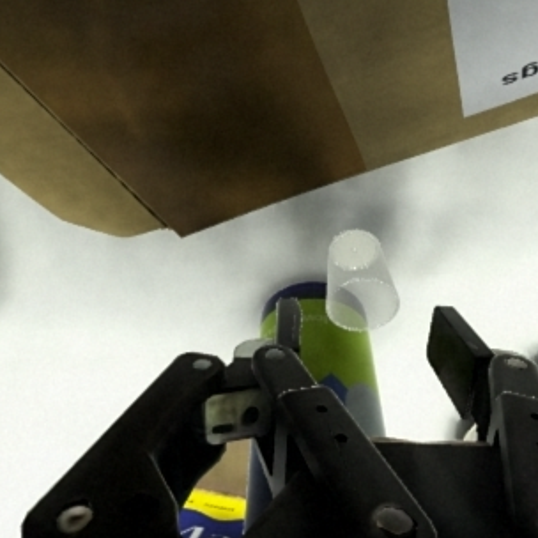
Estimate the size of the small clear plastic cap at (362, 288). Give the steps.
Actual span: about 4.1 cm
Opposite edges: (362, 230), (362, 330)
Span in pixels = 330 - 230 = 100 px
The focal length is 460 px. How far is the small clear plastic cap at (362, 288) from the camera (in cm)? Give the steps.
Depth = focal length * actual span / span in pixels = 460 * 4.1 / 100 = 18.9 cm
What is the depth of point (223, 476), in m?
0.259
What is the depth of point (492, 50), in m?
0.096
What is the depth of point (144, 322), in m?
0.233
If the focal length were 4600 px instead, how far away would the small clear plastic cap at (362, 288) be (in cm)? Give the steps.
Depth = focal length * actual span / span in pixels = 4600 * 4.1 / 100 = 188.6 cm
